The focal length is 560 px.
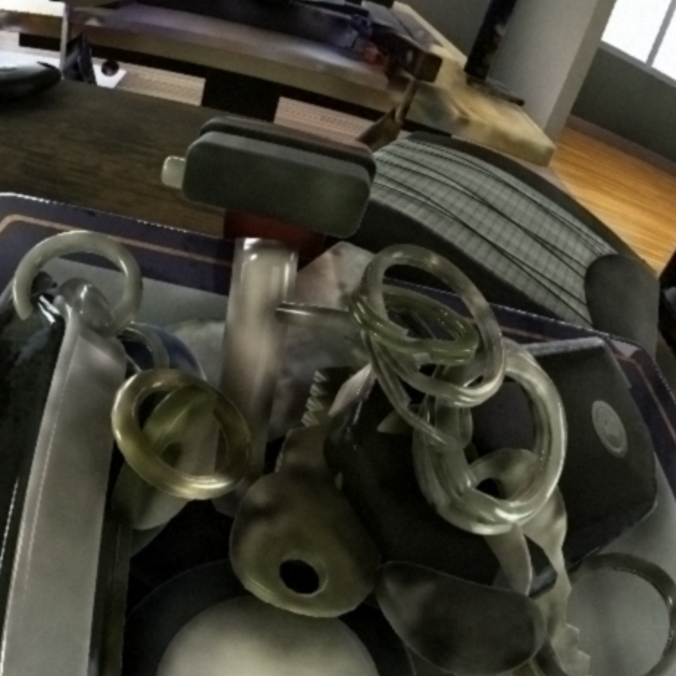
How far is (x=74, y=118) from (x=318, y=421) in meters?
0.185

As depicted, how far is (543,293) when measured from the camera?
0.148 metres

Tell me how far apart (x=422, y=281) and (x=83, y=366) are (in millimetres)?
104

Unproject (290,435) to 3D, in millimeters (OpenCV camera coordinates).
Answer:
(-6, 12, 66)

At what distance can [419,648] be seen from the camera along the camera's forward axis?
0.050 meters

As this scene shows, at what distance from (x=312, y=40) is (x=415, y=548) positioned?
625 millimetres

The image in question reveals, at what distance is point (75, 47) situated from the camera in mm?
453

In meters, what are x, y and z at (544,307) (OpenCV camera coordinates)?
(0.056, -0.008, 0.145)

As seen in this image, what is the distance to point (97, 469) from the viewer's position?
0.150 feet

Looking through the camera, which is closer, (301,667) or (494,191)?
(301,667)

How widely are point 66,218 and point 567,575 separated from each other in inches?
4.25

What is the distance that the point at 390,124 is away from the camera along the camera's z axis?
502 millimetres

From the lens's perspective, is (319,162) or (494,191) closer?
(319,162)

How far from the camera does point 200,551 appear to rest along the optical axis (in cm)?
6.5

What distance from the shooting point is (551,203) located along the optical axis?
18.2cm

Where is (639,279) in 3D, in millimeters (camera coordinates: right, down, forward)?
(105, -18, 175)

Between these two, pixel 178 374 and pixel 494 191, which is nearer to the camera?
pixel 178 374

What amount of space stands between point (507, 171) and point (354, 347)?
0.421ft

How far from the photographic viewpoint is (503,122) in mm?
573

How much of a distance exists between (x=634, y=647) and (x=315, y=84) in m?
0.541

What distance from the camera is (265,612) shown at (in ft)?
0.192
